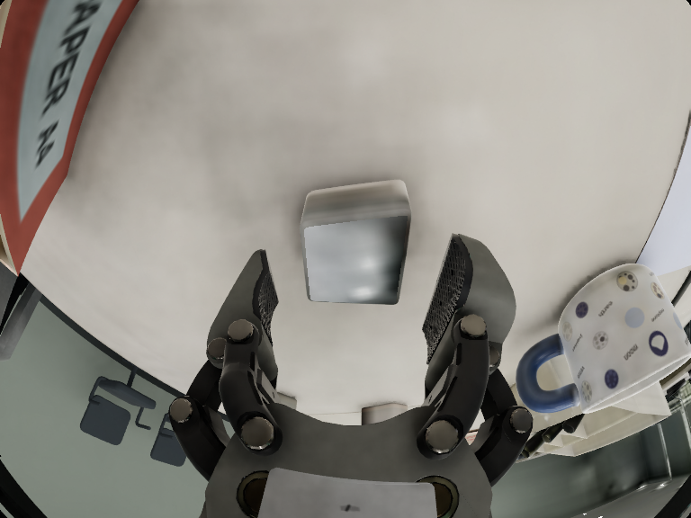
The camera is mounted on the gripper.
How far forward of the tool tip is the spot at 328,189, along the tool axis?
I'd say 0.010 meters.
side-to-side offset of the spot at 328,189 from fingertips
Something like 0.012 meters left.
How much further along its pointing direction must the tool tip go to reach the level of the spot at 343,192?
Close to 0.006 meters.
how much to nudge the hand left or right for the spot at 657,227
Close to 0.210 meters right.
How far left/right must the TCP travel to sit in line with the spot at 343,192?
Something like 0.006 meters left.
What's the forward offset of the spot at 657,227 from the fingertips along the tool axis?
That'd be 0.013 meters.
